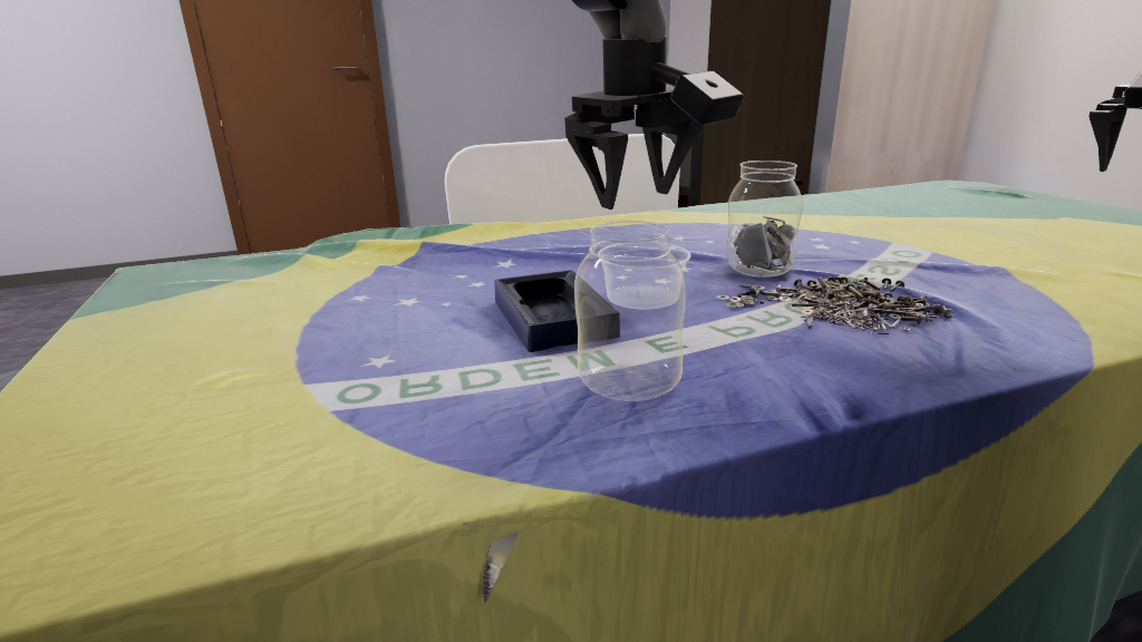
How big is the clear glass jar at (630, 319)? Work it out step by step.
Actual span ≈ 17.5 cm
Edge pixels: (630, 220), (630, 400)
Span in pixels = 400 − 220 = 180 px
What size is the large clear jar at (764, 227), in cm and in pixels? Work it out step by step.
Actual span ≈ 17.6 cm
Edge pixels: (763, 276), (766, 160)
Span in pixels = √((766 − 763)² + (276 − 160)²) = 116 px
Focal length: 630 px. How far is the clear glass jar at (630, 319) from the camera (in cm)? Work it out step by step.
Distance from the camera = focal length × actual span ÷ span in pixels = 630 × 17.5 ÷ 180 = 61.2 cm
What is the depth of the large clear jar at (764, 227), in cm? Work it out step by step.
Distance from the camera = focal length × actual span ÷ span in pixels = 630 × 17.6 ÷ 116 = 95.6 cm
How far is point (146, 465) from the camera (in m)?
0.532
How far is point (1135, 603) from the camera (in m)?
1.283
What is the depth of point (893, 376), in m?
0.647
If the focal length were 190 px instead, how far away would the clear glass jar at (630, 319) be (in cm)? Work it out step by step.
Distance from the camera = focal length × actual span ÷ span in pixels = 190 × 17.5 ÷ 180 = 18.5 cm
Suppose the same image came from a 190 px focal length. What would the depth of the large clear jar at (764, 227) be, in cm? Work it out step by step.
Distance from the camera = focal length × actual span ÷ span in pixels = 190 × 17.6 ÷ 116 = 28.8 cm
